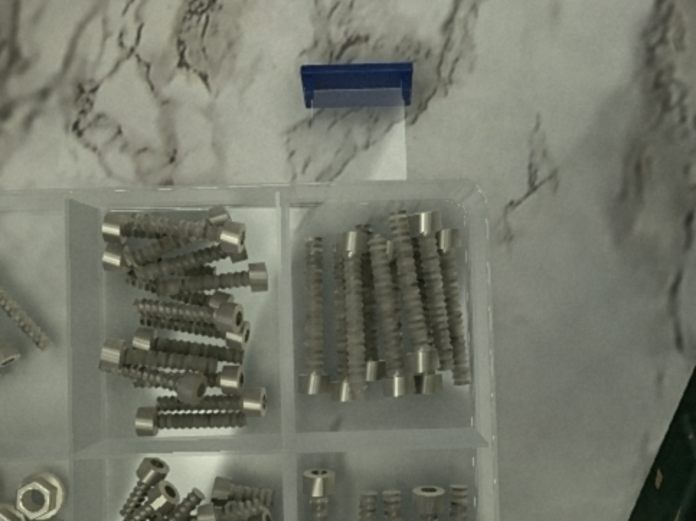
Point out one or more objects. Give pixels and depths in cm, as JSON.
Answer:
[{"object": "loose long screws", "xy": [418, 287], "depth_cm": 17.2}, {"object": "long screw", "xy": [319, 482], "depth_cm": 16.7}]

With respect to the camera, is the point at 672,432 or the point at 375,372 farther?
the point at 672,432

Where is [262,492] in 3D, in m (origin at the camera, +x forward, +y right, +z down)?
(0.171, -0.022, 0.059)

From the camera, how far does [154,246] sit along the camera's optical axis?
0.560ft

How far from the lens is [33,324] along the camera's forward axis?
17.7 cm

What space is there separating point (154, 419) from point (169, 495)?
19 mm

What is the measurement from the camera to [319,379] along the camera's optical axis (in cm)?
16.9

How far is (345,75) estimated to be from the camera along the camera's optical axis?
16.4cm

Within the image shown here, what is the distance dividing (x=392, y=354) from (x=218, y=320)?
43mm

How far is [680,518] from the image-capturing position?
0.192 meters

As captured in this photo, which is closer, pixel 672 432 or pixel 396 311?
pixel 396 311

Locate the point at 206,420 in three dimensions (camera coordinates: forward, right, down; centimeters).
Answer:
(17.2, -3.6, 4.1)

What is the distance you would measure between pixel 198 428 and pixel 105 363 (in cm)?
2.8

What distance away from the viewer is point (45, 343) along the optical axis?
176 millimetres

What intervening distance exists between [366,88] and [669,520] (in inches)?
5.89

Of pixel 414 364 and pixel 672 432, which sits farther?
pixel 672 432

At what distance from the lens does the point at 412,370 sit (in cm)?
16.3

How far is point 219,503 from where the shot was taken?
169 mm
